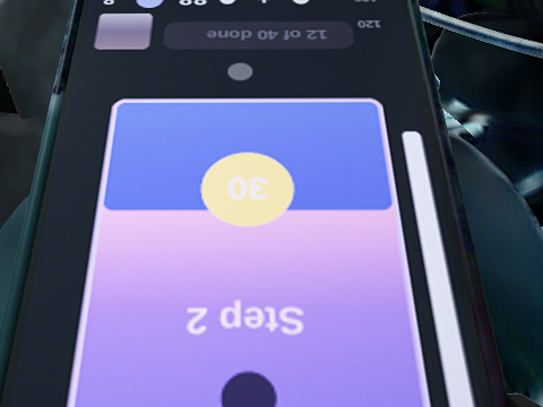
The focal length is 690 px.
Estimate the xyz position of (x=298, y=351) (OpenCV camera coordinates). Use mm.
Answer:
(4, 23, 111)

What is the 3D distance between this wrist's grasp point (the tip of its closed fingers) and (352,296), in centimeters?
2.8

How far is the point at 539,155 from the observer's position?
0.266m

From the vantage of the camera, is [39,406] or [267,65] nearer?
[39,406]

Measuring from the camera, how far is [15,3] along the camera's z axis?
242mm

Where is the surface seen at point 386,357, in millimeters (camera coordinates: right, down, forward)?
(18, 24, 111)

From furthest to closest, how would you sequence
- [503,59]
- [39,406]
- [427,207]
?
[503,59] → [427,207] → [39,406]

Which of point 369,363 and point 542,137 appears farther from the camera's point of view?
point 542,137

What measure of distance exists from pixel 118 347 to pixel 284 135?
53 mm

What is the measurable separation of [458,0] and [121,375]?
0.281m

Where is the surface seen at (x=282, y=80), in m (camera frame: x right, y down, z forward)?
(0.002, -0.026, 0.146)

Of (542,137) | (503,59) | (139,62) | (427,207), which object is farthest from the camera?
(503,59)

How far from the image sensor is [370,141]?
13.7 centimetres

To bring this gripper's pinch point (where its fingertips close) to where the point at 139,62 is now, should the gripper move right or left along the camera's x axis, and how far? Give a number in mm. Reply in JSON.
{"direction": "left", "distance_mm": 24}

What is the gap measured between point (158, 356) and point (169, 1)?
88 millimetres

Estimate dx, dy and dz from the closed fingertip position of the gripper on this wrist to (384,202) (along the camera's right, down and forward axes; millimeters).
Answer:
(25, -37, 16)

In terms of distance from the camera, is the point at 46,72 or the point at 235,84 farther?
the point at 46,72

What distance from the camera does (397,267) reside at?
0.121 metres

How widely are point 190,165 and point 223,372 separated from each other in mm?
42

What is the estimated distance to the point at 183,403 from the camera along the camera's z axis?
0.345ft

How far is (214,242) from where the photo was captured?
12.2 centimetres

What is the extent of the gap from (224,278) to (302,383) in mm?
22

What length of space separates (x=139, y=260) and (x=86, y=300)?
0.44 inches

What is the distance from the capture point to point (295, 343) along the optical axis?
0.366 feet

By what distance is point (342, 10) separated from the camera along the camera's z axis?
0.524 ft

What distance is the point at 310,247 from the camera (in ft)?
0.401
